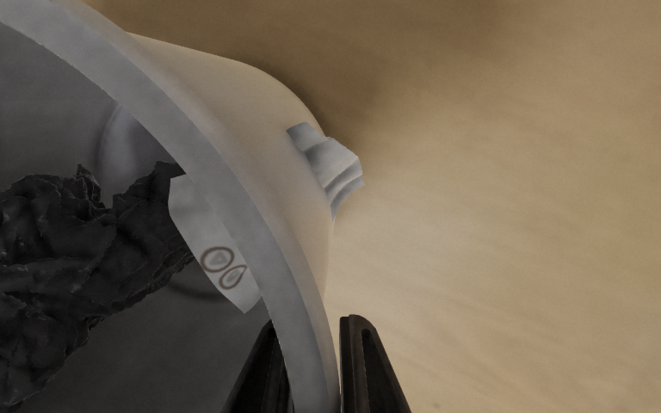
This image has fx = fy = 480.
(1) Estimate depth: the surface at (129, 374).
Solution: The camera is 287mm from the surface at (129, 374).
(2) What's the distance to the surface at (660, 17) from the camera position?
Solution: Roughly 295mm from the viewpoint.
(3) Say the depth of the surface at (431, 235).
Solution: Depth: 350mm.
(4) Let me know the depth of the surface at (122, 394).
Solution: About 272mm.
